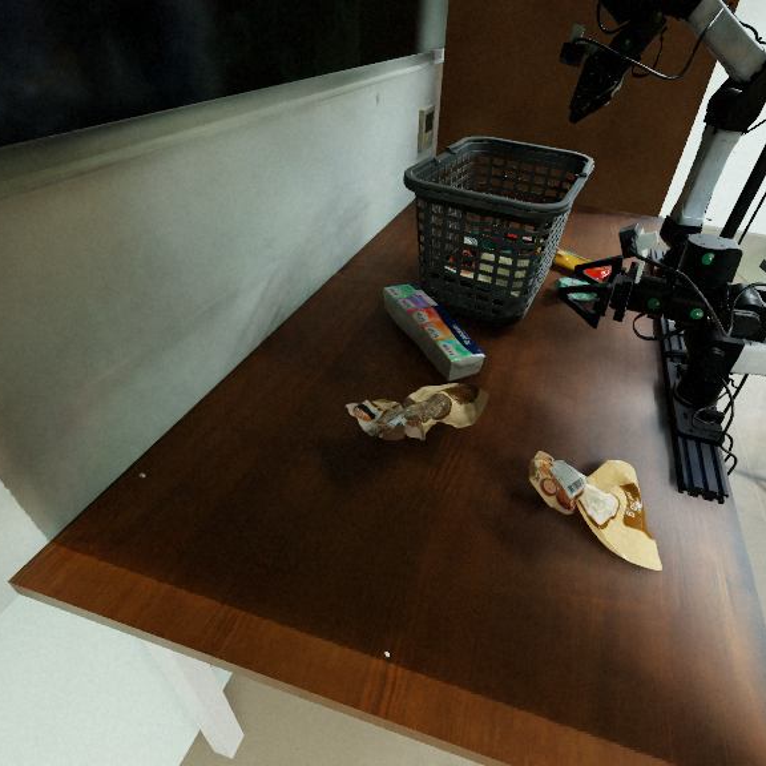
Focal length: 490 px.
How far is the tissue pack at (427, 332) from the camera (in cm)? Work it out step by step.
Real span ≈ 8.0 cm
Edges: (416, 343), (448, 315)
Apparent span = √((448 − 416)² + (343 − 315)²) = 43 px
Depth = focal length × real span / apparent span = 490 × 8.0 / 43 = 91.2 cm
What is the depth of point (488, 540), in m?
0.617
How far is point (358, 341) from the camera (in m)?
0.942
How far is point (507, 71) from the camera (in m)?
1.528
